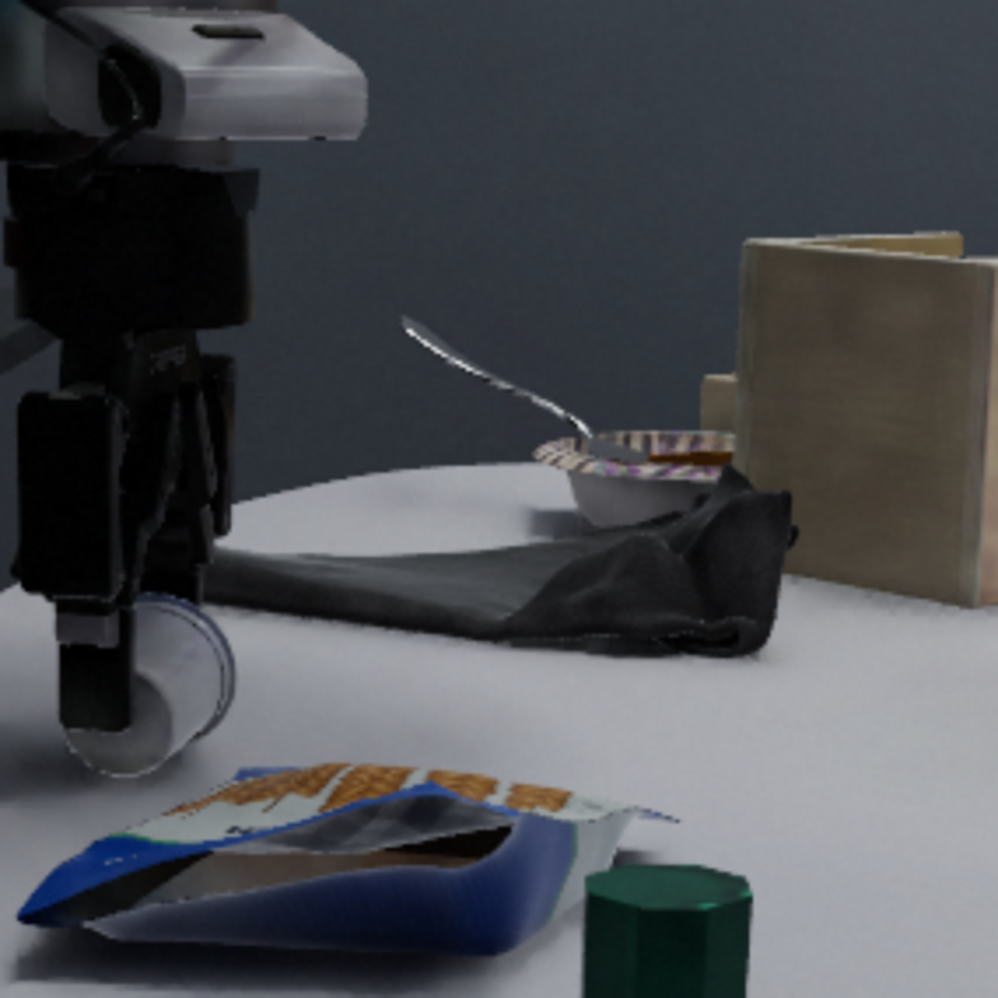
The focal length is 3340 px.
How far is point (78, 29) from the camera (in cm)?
93.8
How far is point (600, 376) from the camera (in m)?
2.810
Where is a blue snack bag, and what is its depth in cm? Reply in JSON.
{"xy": [365, 908], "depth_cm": 82.4}
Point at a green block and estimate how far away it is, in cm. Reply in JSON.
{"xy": [695, 982], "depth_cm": 74.0}
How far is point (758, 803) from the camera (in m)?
1.012
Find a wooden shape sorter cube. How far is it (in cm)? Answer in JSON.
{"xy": [929, 376], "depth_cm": 136.4}
